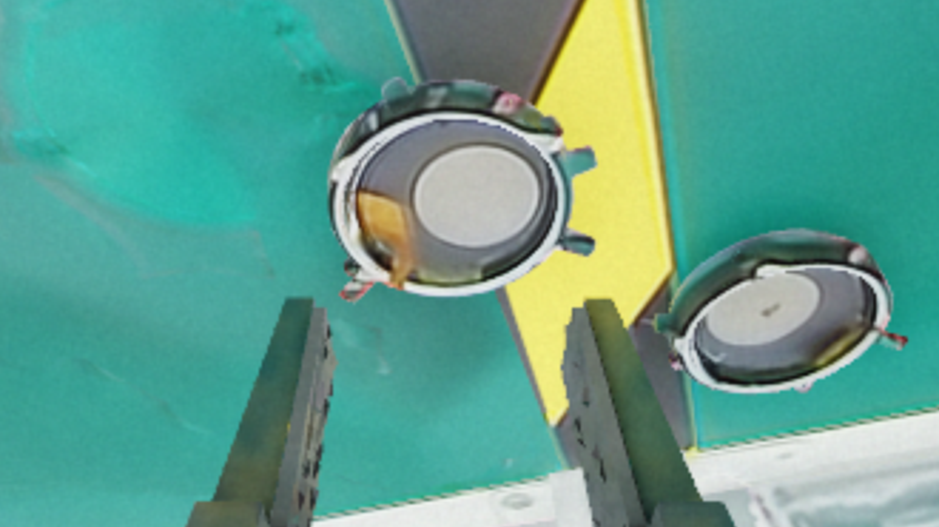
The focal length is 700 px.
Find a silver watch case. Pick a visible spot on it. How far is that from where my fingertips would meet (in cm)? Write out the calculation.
Where the fingertips would meet: pixel (448, 339), depth ≈ 11.3 cm
Silver watch case: pixel (476, 212), depth ≈ 14.3 cm
Forward = object depth − fingertip depth = 14.3 − 11.3 = 3.0 cm
Right of the fingertips ≈ 0.7 cm
Down from the fingertips ≈ -2.3 cm
Straight-line distance = √(forward² + right² + down²) = √(3.0² + 0.7² + (-2.3)²) = 3.8 cm
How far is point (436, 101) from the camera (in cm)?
11.9
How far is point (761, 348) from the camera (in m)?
0.176
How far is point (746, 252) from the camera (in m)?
0.149
